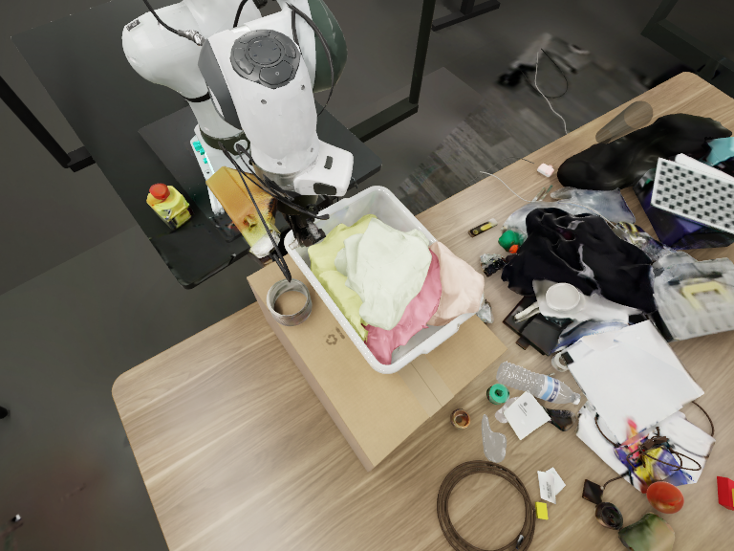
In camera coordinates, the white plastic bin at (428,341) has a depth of 72.9 cm.
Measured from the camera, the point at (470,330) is 84.9 cm away.
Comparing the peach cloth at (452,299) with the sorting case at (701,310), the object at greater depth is the sorting case.
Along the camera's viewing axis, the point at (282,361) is 106.1 cm out.
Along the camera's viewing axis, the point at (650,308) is 110.5 cm out.
